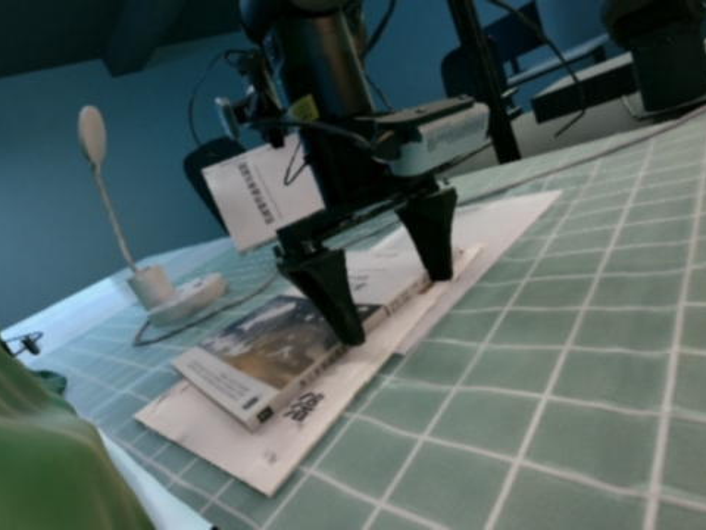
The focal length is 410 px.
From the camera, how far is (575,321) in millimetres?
239

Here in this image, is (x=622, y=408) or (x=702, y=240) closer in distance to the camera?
(x=622, y=408)

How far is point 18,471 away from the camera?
10.8cm

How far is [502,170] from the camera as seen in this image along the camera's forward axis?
645mm

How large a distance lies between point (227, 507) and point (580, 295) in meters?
0.240

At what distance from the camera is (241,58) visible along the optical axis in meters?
0.840

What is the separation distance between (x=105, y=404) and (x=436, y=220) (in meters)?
0.391

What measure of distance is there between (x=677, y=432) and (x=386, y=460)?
120 mm

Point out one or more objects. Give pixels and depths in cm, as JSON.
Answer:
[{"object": "white table lamp", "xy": [91, 131], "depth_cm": 61.1}, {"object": "white book", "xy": [346, 380], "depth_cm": 27.2}]

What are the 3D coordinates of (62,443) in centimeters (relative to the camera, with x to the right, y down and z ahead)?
(-10.8, 6.6, 15.1)

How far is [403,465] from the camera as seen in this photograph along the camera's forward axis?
0.196 meters

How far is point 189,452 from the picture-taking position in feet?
0.912

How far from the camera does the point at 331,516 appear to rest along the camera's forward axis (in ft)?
0.612

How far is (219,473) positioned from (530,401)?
18.0 centimetres

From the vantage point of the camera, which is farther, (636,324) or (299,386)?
(299,386)

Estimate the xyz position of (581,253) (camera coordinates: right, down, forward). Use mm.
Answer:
(169, -8, 308)

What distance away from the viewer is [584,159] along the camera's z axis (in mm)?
500

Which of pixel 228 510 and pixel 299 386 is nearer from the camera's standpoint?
pixel 228 510
